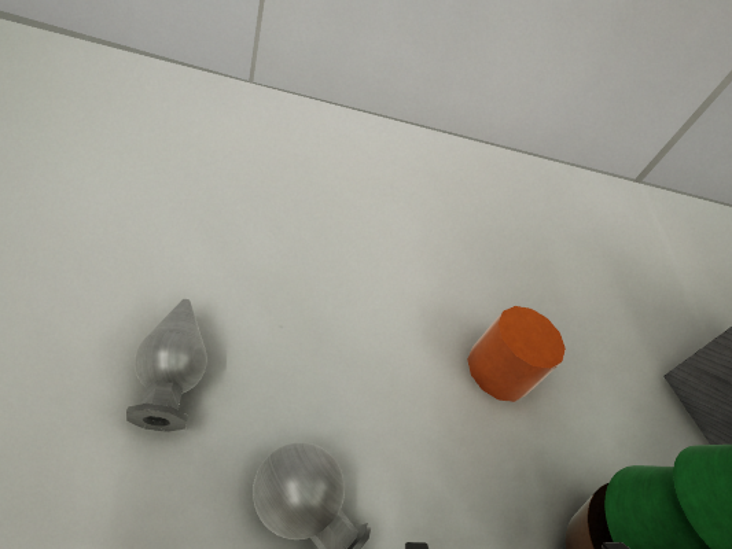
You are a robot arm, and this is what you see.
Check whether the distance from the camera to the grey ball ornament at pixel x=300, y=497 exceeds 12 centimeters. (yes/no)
yes
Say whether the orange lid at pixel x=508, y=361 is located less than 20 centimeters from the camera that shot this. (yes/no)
no
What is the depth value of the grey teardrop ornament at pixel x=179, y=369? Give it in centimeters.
Somewhere near 26.0 centimeters.
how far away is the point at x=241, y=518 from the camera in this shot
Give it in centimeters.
I'd estimate 25.6 centimeters.
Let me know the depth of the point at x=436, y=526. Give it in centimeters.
About 28.3 centimeters.
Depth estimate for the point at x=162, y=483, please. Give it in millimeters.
The depth is 254 millimeters.
